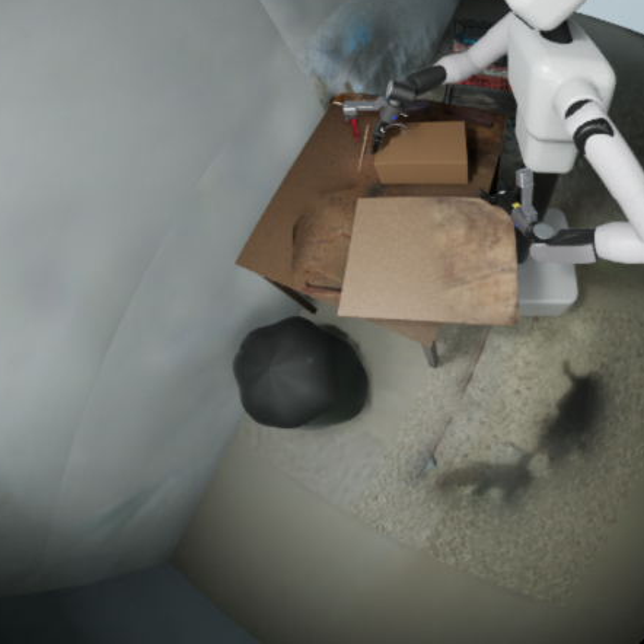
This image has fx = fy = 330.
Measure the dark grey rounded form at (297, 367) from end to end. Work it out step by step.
Real size ≈ 46.3 cm
Endpoints: (285, 317), (314, 429)
Size in pixels = √((314 - 285)² + (429 - 317)²) = 116 px
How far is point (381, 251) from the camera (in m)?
1.021
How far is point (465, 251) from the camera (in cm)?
90.4
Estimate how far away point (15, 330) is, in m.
0.672
